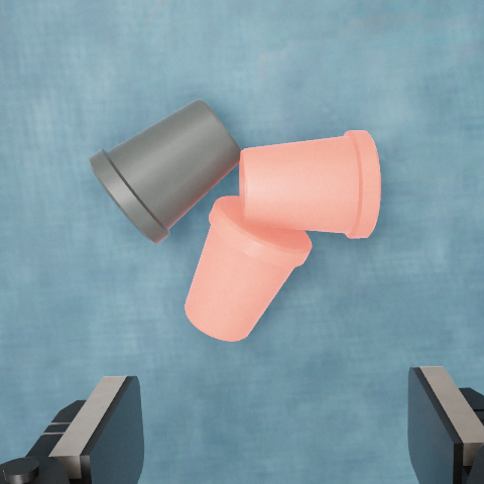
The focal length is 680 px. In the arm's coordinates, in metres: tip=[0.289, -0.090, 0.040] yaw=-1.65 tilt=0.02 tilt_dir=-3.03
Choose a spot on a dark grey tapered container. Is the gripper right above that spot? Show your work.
Dark grey tapered container: pixel (188, 146)
Where the gripper would land: (275, 320)
Error right in the image: about -0.020 m
Error up in the image: about 0.056 m
Image right, in the arm's axes = (cos(yaw), sin(yaw)) = (cos(-1.65), sin(-1.65)) = (-0.079, -0.997)
Image up, in the arm's axes = (-sin(yaw), cos(yaw)) = (0.997, -0.079)
Move = error right * image right + error up * image up = -0.020 * (-0.079, -0.997) + 0.056 * (0.997, -0.079) = (0.057, 0.016) m
New position = tip + move = (0.289, -0.090) + (0.057, 0.016) = (0.346, -0.074) m
Length of the move = sqrt(0.057^2 + 0.016^2) = 0.059 m
Lined up (within 0.02 m)? 0.059 >= 0.02, so no
